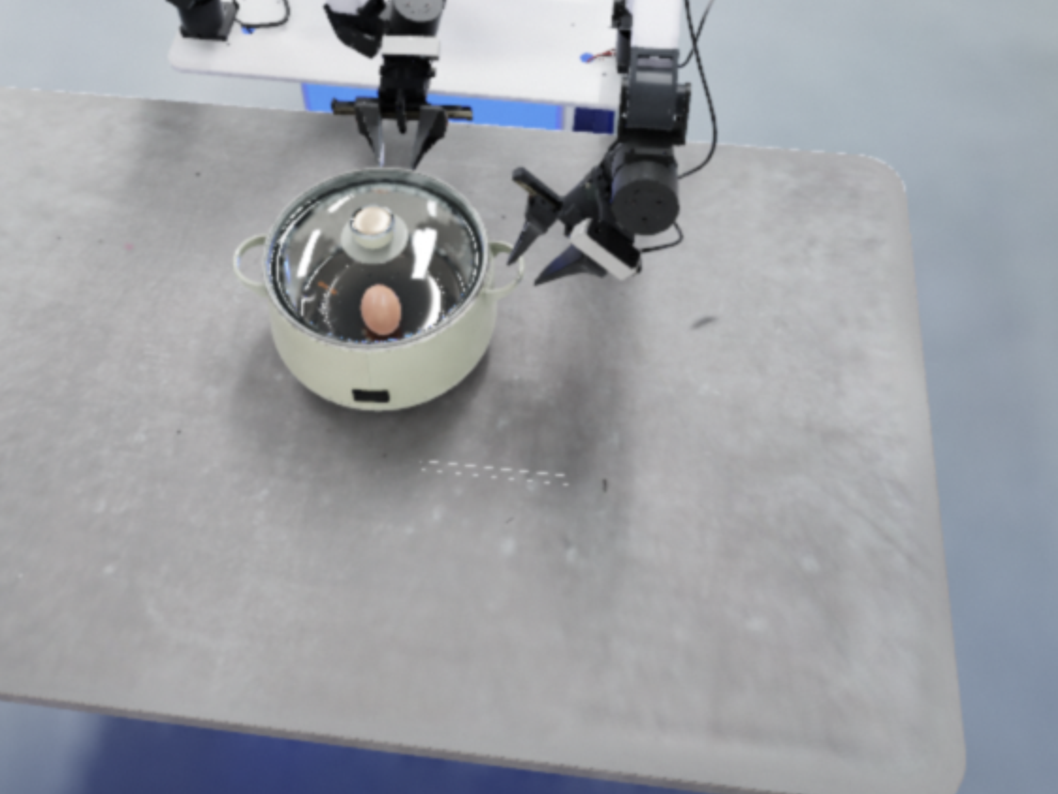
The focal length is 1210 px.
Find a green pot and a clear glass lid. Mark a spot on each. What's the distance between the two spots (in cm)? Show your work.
Green pot: at (430, 365), depth ≈ 123.4 cm
Clear glass lid: at (362, 258), depth ≈ 122.6 cm
Gap across the image ≈ 12.9 cm
Depth gap = 123.4 - 122.6 = 0.8 cm
Straight-line distance = √(gap across the image² + depth gap²) = √(12.9² + 0.8²) = 12.9 cm
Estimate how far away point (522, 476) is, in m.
1.252
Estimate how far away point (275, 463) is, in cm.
126.5
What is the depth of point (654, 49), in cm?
112.0
